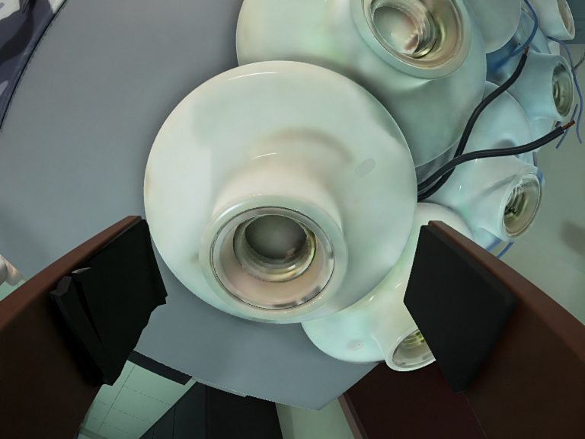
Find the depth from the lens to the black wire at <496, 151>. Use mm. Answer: The distance from the camera to the black wire at <496, 151> comes out to 93 millimetres.
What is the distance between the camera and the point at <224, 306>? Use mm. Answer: The camera is separated from the point at <224, 306> by 138 millimetres.
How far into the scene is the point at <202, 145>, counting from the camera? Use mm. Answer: Looking through the camera, the point at <202, 145> is about 102 millimetres away.
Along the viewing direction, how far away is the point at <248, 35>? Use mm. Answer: The point at <248, 35> sits 98 millimetres from the camera.
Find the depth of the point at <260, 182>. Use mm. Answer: The camera sees the point at <260, 182> at a depth of 84 millimetres.
